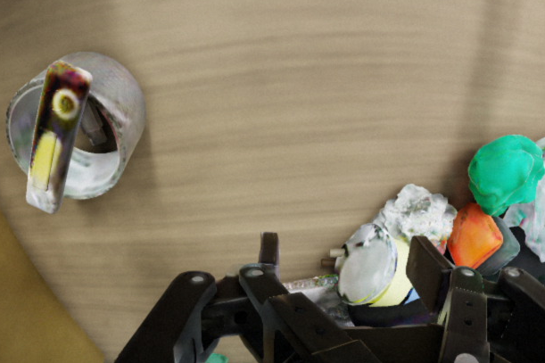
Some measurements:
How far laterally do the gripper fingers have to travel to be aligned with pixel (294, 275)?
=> 1.8 centimeters left
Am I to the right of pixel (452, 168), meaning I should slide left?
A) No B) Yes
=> A
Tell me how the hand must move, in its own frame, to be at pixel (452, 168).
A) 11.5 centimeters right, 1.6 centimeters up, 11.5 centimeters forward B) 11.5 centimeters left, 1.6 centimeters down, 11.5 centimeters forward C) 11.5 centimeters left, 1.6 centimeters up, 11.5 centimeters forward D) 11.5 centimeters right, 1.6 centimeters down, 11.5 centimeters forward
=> A
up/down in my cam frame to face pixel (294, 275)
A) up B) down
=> B
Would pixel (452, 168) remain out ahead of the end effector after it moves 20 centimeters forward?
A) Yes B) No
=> B
